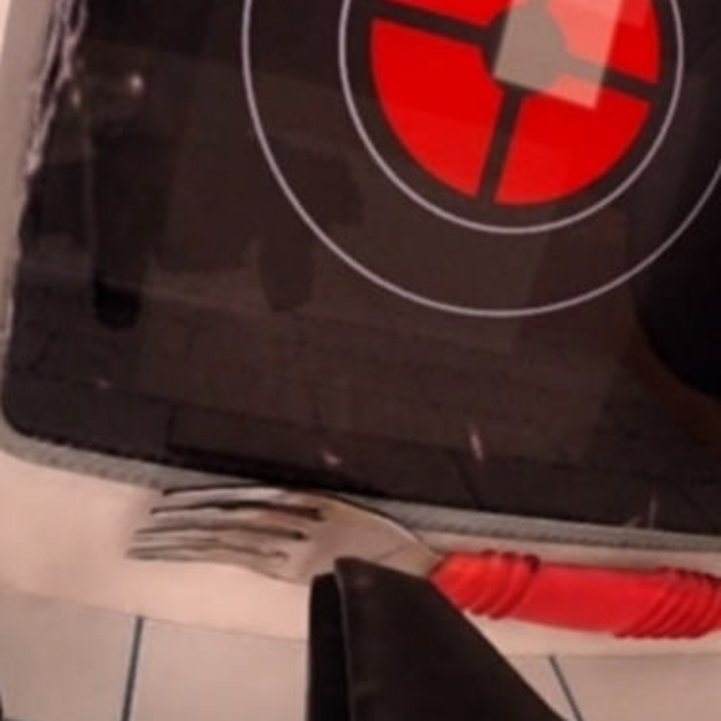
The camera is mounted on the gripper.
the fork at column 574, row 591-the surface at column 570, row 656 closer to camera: The fork at column 574, row 591
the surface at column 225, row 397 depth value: 130 mm
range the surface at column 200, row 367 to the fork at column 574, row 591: 90 mm
